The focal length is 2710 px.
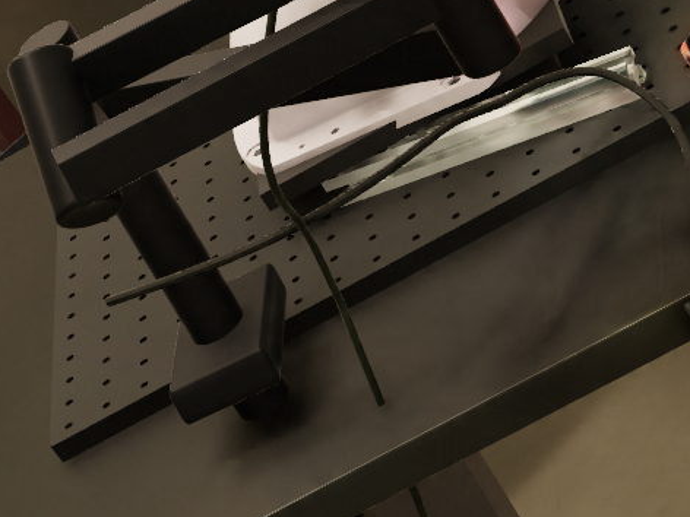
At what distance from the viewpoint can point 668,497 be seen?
2.724 m

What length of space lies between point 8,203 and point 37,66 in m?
0.693

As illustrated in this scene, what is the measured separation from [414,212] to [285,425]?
160mm

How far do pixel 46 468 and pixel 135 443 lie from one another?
6.5 cm

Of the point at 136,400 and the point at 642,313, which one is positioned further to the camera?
the point at 136,400

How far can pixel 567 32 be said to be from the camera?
5.056 ft

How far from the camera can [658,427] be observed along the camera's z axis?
282.9 cm

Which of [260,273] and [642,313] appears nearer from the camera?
[642,313]

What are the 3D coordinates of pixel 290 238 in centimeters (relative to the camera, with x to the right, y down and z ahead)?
(-3.2, -1.2, 159.6)

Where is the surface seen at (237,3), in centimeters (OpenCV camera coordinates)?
(-4.7, -11.2, 119.5)

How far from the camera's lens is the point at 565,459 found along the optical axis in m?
2.872

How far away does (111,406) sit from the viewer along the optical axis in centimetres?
154.5

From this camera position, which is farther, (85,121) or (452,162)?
(452,162)

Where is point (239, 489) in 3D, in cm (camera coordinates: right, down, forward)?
(-5.6, 12.2, 142.5)

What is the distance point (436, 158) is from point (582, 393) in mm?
239

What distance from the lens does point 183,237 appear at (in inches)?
56.71

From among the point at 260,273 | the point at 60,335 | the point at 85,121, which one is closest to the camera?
the point at 85,121

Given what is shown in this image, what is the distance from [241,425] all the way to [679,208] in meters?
0.266

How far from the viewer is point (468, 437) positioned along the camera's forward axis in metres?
1.376

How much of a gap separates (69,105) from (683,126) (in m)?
0.414

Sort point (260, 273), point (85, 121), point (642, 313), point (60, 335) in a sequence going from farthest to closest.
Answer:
point (60, 335)
point (260, 273)
point (642, 313)
point (85, 121)

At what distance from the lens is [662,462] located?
2.776 meters

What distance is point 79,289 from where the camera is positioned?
168.8 cm
